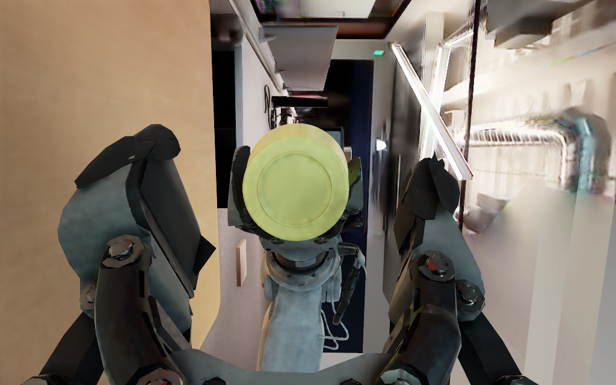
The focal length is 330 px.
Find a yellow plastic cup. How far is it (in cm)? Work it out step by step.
Pixel: (310, 178)
Edges: (243, 182), (348, 182)
Apparent size = 348 − 243 = 105 px
True size ≈ 5.2 cm
Distance = focal length × true size / apparent size = 330 × 5.2 / 105 = 16.3 cm
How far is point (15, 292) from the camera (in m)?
0.30
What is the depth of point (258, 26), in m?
1.37
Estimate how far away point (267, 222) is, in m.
0.17
